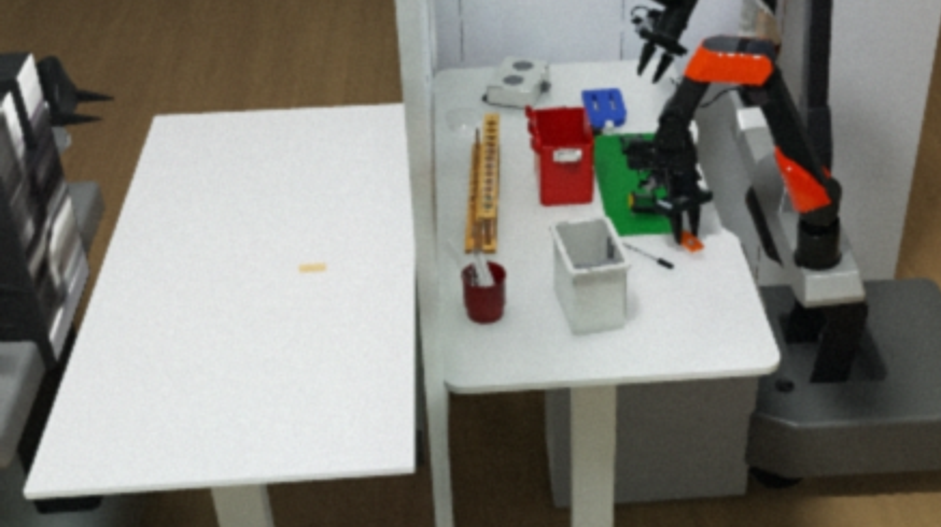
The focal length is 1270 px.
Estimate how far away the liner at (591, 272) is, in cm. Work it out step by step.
True size ≈ 21.3 cm
Edge pixels: (588, 217), (596, 333)
Size in pixels = √((596 - 588)² + (333 - 217)²) = 116 px
Depth = focal length · true size / size in pixels = 1270 · 21.3 / 116 = 233.2 cm
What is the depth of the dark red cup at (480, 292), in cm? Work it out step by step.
True size ≈ 7.5 cm
Edge pixels: (463, 292), (506, 292)
Size in pixels = 506 - 463 = 43 px
Depth = focal length · true size / size in pixels = 1270 · 7.5 / 43 = 221.5 cm
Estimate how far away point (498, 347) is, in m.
2.233
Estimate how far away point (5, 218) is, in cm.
210.9
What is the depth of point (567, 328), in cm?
227.6
